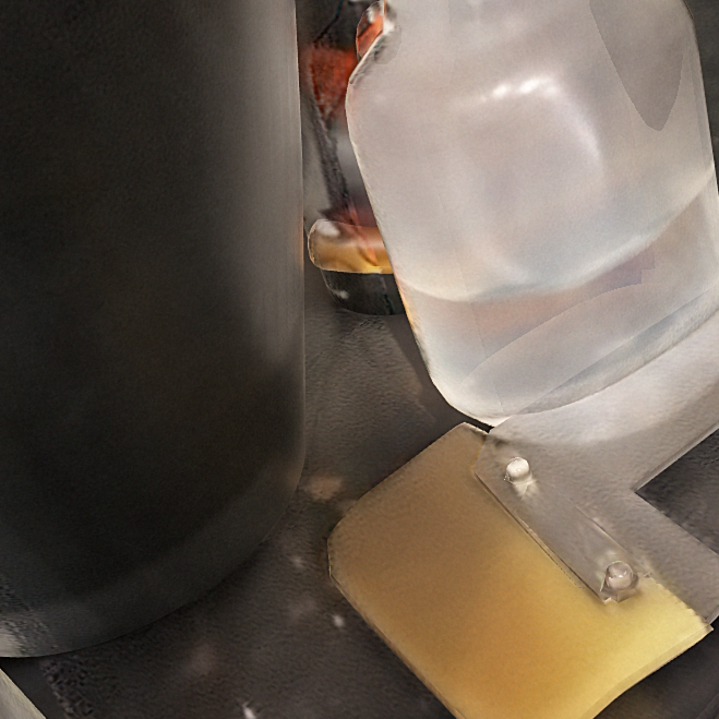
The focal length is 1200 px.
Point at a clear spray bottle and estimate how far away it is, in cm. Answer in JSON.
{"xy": [514, 199], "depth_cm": 27.1}
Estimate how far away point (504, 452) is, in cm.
29.3
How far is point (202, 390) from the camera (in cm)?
23.9
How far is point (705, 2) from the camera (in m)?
0.295
